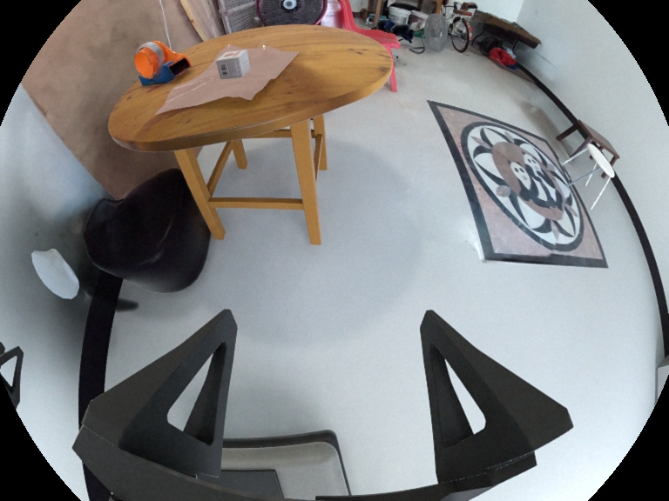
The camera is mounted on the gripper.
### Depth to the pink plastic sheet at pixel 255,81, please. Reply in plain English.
It's about 30.3 cm away.

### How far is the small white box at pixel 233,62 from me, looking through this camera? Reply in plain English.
Depth: 30.1 cm.

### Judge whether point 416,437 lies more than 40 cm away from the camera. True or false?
True

